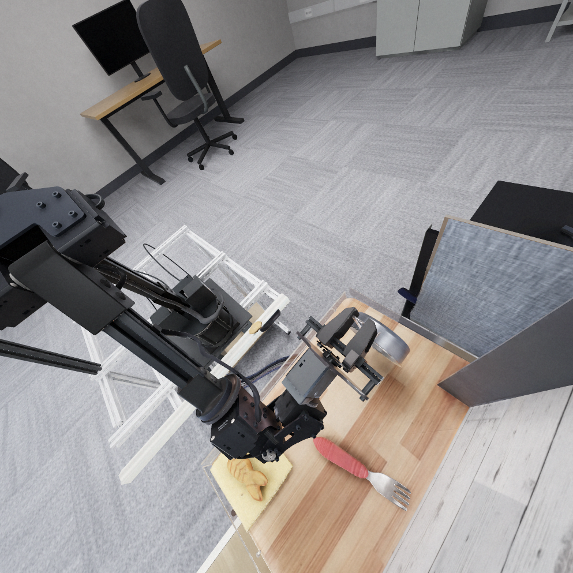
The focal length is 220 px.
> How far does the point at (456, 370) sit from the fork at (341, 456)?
22.1 cm.
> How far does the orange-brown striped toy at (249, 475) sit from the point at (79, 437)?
140.2 cm.
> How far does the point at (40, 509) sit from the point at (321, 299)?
161.9 cm.
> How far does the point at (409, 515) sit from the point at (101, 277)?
44.1 cm.
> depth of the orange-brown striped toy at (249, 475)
33.8 cm.
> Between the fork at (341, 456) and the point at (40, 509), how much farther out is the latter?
71.5 cm.
